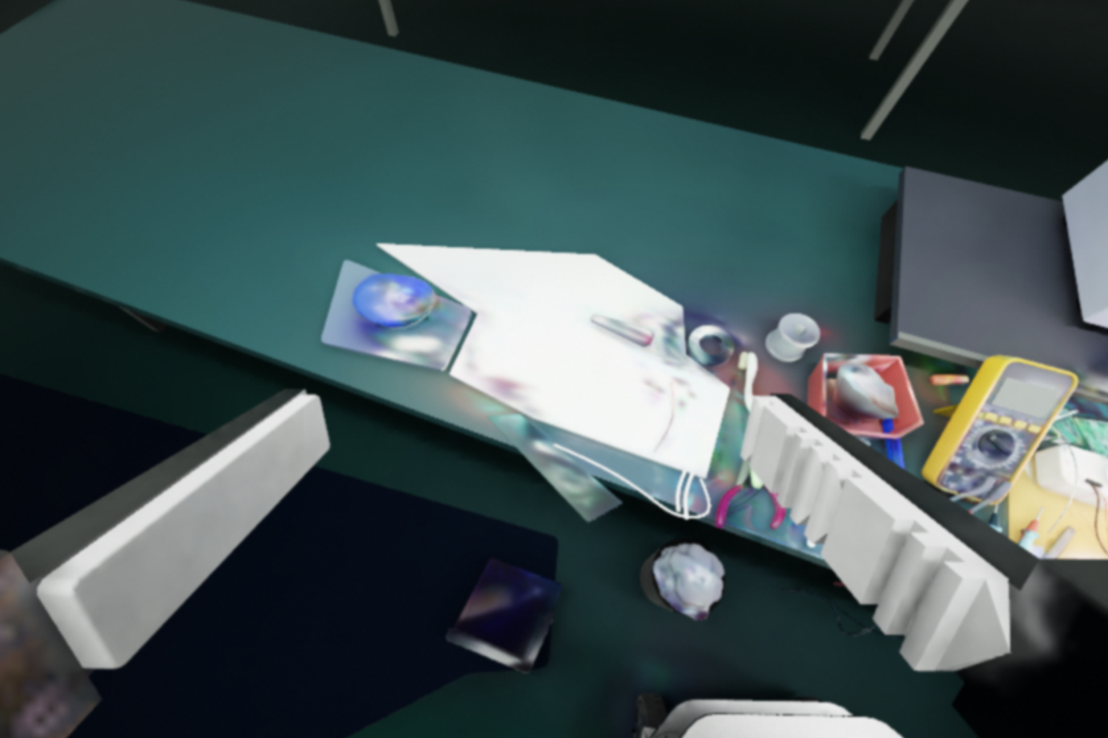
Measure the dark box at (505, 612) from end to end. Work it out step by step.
Real span: about 21.1 cm
Edge pixels: (469, 597), (547, 630)
Apparent span = sqrt((547 - 469)^2 + (630 - 597)^2) = 85 px
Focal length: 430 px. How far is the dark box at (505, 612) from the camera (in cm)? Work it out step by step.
Distance = focal length * real span / apparent span = 430 * 21.1 / 85 = 106.7 cm
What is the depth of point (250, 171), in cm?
85.2
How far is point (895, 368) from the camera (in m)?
0.617
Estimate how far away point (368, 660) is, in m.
1.118
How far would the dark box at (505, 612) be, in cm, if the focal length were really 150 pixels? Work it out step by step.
Distance = focal length * real span / apparent span = 150 * 21.1 / 85 = 37.2 cm
